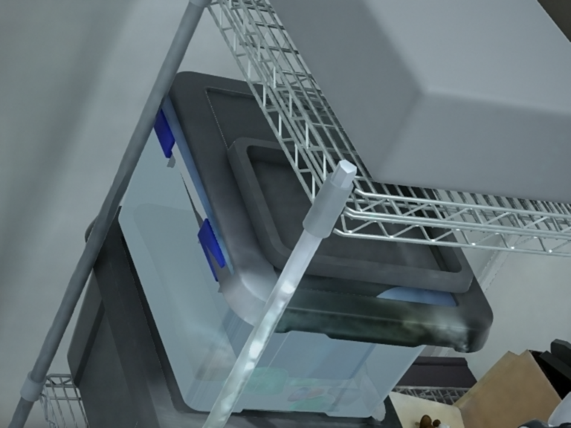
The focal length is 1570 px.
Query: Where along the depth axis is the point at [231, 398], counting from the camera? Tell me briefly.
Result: Looks like 2.06 meters.
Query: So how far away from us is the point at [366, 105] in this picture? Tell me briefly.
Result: 1.94 meters or so.
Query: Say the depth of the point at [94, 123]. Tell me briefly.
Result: It's about 3.03 meters away.
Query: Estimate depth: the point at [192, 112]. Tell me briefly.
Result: Roughly 2.40 meters from the viewpoint.
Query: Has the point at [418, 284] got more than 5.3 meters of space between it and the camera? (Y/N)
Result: N
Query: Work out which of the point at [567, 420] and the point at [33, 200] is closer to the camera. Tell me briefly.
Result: The closer one is the point at [567, 420].
